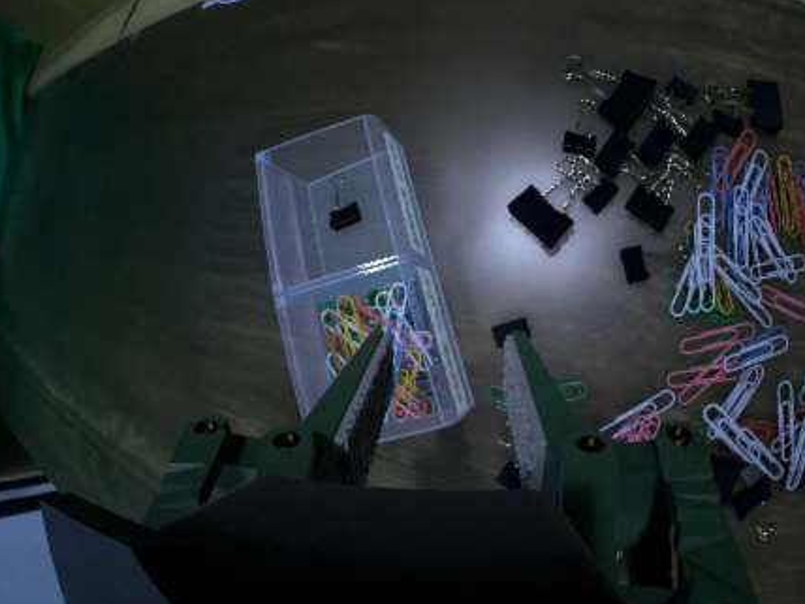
Tool tip up/down in camera frame to the binder clip near column 615, row 157 ... up
the surface at column 715, row 174 offset from the gripper tips along pointing direction ... 3 in
distance from fingertips to the surface at column 783, row 181 ... 9 in
gripper line to the surface at column 715, row 174, vertical (wrist cam) ... up: 3 in
Gripper-view vertical move to the surface at column 584, row 149 ... up
fingertips to the binder clip near column 615, row 157 along approach axis ... 3 in
jaw tips to the surface at column 584, row 149 forward along the tool axis ... 3 in
